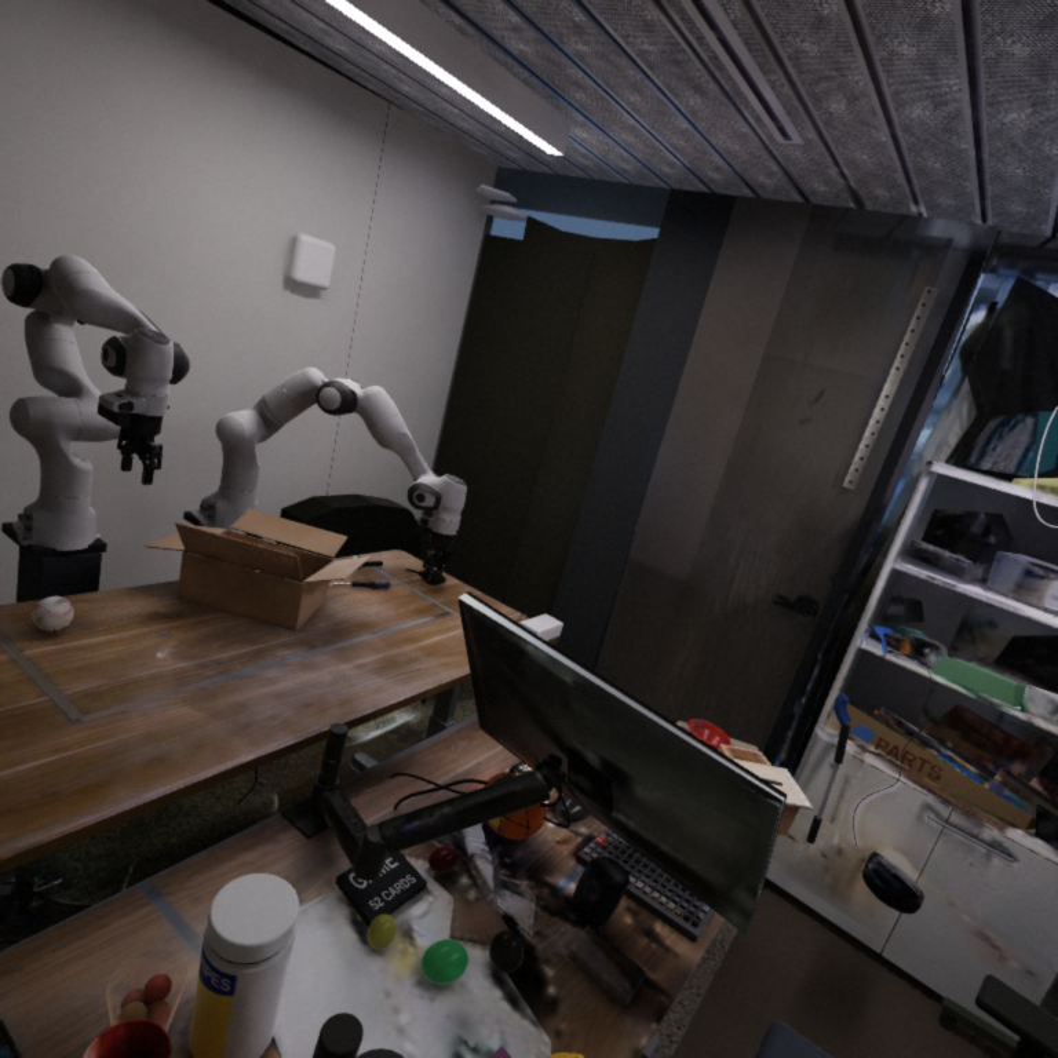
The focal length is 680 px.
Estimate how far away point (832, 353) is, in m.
2.625
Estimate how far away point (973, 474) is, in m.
2.083
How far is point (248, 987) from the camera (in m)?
0.819
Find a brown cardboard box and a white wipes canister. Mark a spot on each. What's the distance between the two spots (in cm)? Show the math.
Brown cardboard box: at (266, 590), depth ≈ 167.8 cm
White wipes canister: at (240, 1003), depth ≈ 82.3 cm
Offset in the image plane ≈ 52.0 cm
Depth offset = 167.8 - 82.3 = 85.5 cm
Straight-line distance = √(offset in the image plane² + depth offset²) = √(52.0² + 85.5²) = 100.1 cm
